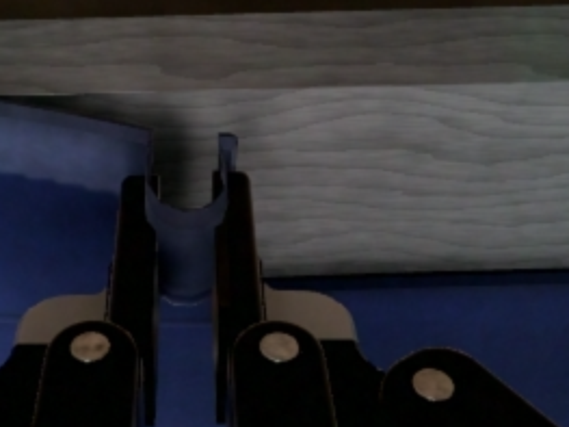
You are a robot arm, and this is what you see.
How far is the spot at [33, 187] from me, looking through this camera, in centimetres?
15.8cm

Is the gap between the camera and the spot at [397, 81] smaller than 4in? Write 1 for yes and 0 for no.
0

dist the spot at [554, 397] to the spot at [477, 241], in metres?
0.071m

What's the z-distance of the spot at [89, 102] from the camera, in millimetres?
154mm

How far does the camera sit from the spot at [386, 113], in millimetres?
161mm

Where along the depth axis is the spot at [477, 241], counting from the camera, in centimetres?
19.4cm

